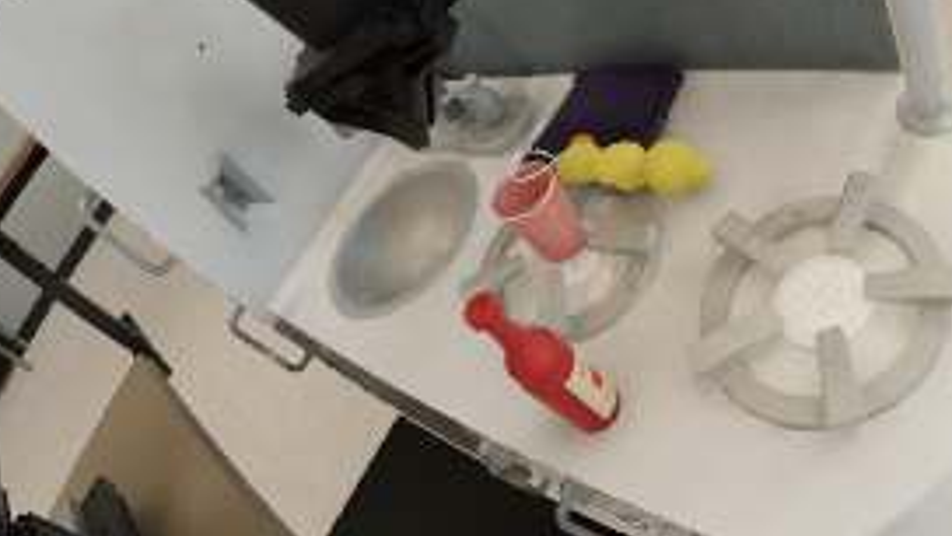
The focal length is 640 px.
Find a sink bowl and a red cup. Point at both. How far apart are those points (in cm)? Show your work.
Sink bowl: at (400, 264), depth ≈ 58.1 cm
Red cup: at (558, 243), depth ≈ 37.7 cm
Gap in the image plane ≈ 15.0 cm
Depth gap = 58.1 − 37.7 = 20.4 cm
Distance = √(gap in the image plane² + depth gap²) = √(15.0² + 20.4²) = 25.3 cm
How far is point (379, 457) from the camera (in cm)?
104.4
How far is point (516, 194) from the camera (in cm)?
39.1
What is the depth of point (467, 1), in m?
0.54
